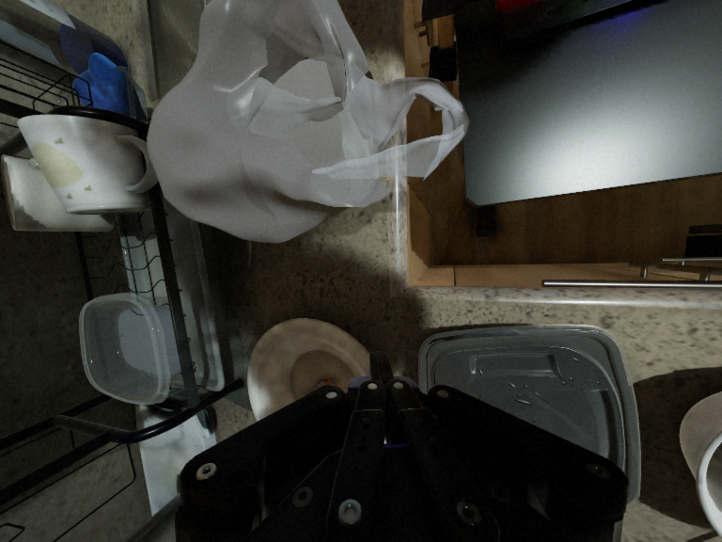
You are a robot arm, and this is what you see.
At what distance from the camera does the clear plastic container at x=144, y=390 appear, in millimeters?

It's about 366 millimeters away.

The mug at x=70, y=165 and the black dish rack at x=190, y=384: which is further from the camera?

It's the black dish rack.

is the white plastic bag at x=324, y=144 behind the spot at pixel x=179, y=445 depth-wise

No

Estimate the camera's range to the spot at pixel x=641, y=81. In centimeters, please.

Its depth is about 21.4 centimeters.

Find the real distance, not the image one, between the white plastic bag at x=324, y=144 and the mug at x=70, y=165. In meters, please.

Looks like 0.291 meters.

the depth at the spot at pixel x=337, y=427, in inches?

It's roughly 3.9 inches from the lens.

